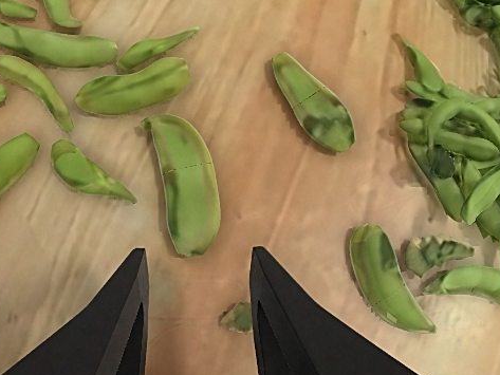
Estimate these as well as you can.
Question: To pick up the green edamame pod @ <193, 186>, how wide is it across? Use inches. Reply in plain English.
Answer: My estimate is 0.8in.

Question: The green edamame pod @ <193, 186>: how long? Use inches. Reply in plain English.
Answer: About 1.3in.

